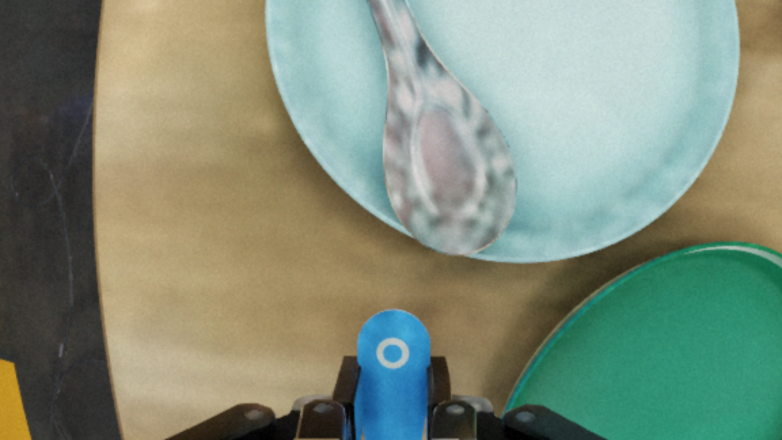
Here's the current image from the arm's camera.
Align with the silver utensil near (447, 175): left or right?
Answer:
Right.
